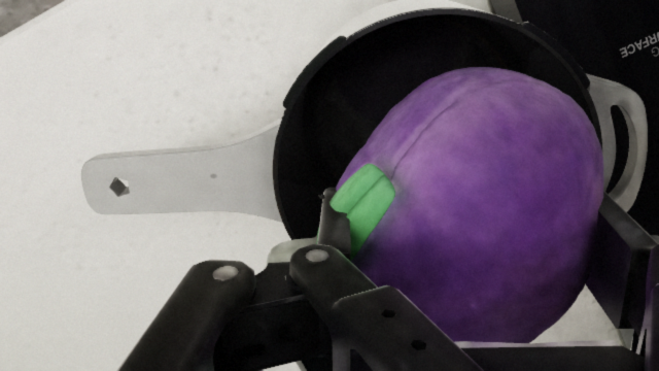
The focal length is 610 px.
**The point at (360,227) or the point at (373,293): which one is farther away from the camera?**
point at (360,227)

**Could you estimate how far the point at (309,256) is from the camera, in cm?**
12.5

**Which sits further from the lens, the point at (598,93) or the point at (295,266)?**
point at (598,93)

